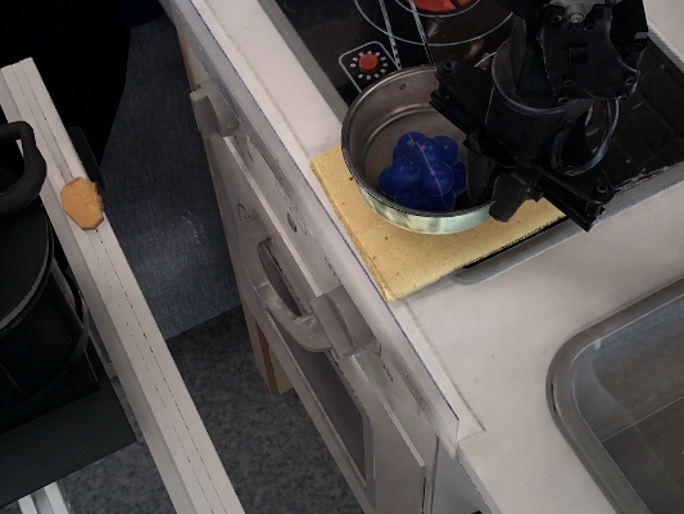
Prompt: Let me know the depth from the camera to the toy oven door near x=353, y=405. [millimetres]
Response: 765 mm

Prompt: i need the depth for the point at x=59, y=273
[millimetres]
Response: 503 mm

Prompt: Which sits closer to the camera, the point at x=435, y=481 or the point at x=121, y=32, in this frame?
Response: the point at x=435, y=481

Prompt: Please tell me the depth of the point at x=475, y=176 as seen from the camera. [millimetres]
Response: 518 mm

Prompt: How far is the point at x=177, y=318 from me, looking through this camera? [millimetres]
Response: 1240 mm

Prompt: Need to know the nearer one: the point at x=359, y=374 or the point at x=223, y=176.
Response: the point at x=359, y=374

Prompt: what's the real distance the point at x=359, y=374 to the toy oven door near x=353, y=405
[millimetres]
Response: 91 mm

